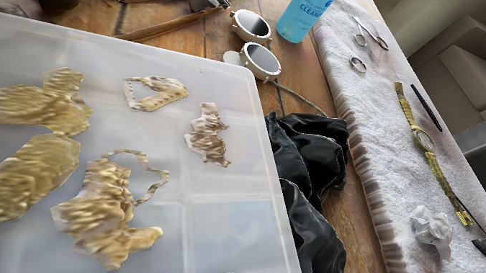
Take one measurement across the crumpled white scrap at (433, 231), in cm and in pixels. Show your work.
Real span: about 2.8 cm
Opposite edges: (425, 243), (446, 215)
Apparent span = sqrt((446 - 425)^2 + (243 - 215)^2) = 35 px
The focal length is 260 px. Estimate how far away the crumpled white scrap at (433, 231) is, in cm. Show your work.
Distance = focal length * real span / apparent span = 260 * 2.8 / 35 = 20.8 cm
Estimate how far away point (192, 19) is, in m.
0.259
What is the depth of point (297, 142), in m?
0.202
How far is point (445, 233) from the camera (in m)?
0.191
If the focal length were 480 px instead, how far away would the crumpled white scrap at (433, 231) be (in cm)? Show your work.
Distance = focal length * real span / apparent span = 480 * 2.8 / 35 = 38.4 cm
